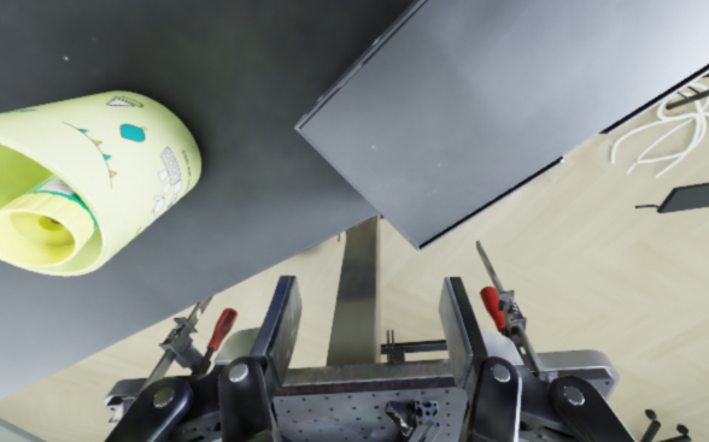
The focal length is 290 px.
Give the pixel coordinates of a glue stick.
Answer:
[41,239]

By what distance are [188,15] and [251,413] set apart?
0.717 ft

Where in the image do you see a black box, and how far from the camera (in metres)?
(516, 188), 0.148 metres

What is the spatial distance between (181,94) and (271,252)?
0.479 feet

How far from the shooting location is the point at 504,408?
0.249 feet

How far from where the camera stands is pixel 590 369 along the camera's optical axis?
32.3 cm

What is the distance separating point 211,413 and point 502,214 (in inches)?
45.79

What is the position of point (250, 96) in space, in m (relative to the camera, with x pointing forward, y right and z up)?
(0.207, -0.071, 0.087)

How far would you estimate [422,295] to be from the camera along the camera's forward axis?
4.396 feet

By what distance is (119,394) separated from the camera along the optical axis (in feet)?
1.398

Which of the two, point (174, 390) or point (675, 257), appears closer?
point (174, 390)

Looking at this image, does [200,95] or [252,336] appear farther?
[200,95]

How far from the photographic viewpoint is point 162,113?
207 millimetres

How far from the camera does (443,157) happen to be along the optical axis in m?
0.142

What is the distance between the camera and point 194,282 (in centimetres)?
31.5

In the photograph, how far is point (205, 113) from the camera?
0.216 meters

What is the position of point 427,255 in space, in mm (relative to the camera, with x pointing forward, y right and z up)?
(1208, 316, -145)

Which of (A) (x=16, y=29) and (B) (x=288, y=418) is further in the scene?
(B) (x=288, y=418)

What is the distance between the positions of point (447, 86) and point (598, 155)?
1128 millimetres
